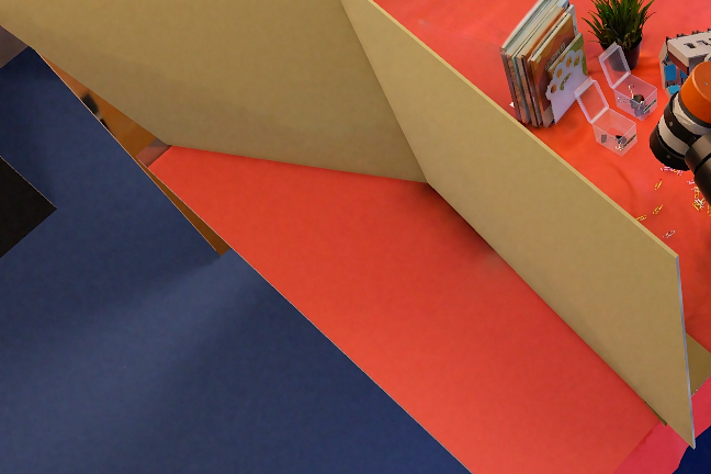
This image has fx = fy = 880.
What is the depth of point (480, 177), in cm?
147.3
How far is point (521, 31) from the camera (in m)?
1.775
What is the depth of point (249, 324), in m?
2.786
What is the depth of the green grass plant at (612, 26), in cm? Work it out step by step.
True span ≈ 13.7 cm
Edge pixels: (581, 18), (642, 35)
Apparent span = √((642 - 581)² + (35 - 18)²) = 63 px
Depth = focal length · true span / apparent span = 880 · 13.7 / 63 = 191.4 cm
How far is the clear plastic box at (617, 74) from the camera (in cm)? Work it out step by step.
True span ≈ 16.6 cm
Edge pixels: (600, 54), (650, 112)
Apparent span = √((650 - 600)² + (112 - 54)²) = 77 px
Depth = focal length · true span / apparent span = 880 · 16.6 / 77 = 189.7 cm
